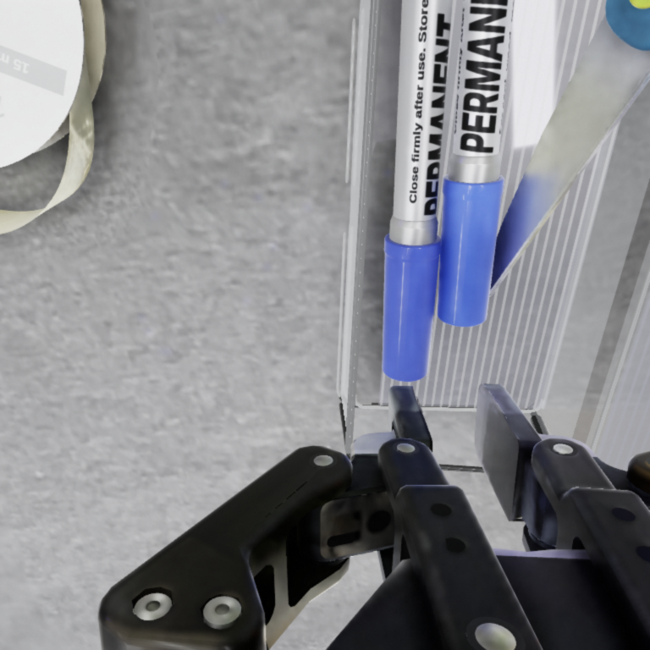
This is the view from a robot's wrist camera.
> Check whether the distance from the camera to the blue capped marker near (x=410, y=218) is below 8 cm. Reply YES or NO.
NO
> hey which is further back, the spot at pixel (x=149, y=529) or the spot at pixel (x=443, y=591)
the spot at pixel (x=149, y=529)
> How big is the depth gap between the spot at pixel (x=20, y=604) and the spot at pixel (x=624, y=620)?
approximately 20.1 cm
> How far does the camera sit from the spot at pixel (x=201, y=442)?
approximately 23.0 cm
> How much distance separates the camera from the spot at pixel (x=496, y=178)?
approximately 15.7 cm
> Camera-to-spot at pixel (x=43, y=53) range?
approximately 14.5 cm
